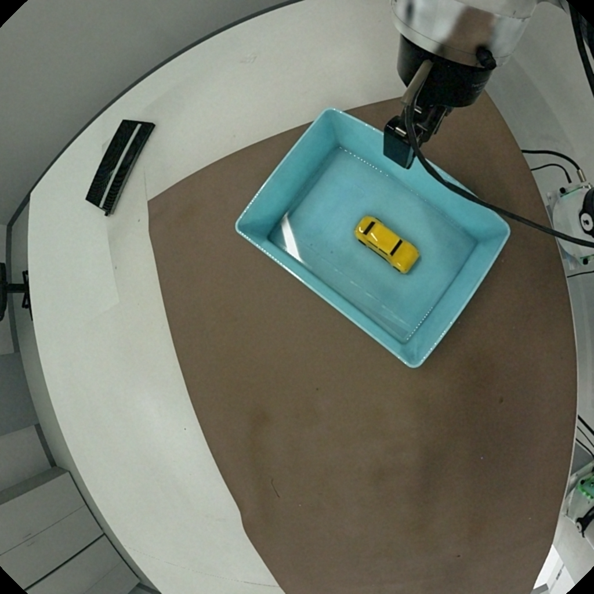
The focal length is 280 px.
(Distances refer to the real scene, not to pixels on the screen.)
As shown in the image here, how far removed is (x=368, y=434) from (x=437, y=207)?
1.330 ft

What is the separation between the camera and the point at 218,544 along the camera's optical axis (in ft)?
1.749

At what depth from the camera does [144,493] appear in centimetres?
59.2

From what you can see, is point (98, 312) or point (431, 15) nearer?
point (431, 15)

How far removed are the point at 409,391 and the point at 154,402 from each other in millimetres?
547

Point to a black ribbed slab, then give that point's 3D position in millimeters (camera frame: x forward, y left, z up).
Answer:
[131,139], at (552, 433, 413)

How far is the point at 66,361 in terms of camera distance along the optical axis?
2.164 feet

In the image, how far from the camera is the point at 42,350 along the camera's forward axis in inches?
28.12

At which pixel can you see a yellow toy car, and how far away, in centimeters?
(393,252), 39.1 centimeters

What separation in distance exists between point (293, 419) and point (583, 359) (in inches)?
57.18

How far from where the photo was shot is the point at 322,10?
43.9 centimetres

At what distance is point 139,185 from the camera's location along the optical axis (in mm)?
561

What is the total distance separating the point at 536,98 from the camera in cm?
62.9

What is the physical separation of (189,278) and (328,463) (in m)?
0.450

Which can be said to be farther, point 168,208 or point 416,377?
point 168,208

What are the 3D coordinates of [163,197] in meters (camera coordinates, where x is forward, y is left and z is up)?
(0.538, 0.297, 0.221)

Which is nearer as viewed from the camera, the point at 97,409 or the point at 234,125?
the point at 234,125

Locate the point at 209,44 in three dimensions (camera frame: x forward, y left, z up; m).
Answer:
(0.520, 0.248, 0.713)

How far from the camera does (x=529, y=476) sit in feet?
1.135
